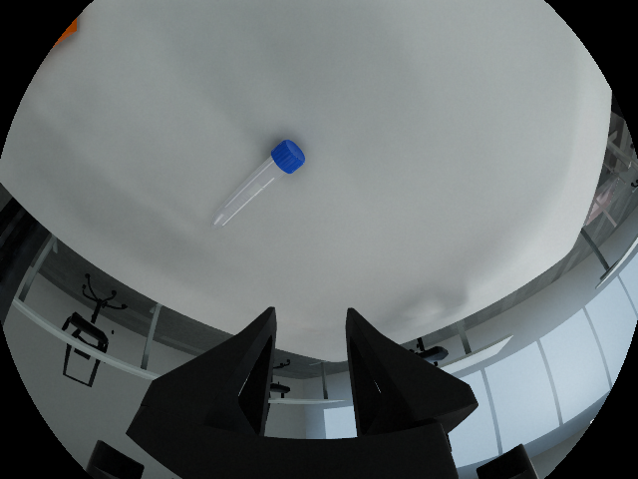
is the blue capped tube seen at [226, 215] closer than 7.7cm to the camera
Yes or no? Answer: no
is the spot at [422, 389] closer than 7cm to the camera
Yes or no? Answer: yes
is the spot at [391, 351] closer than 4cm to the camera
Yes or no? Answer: no
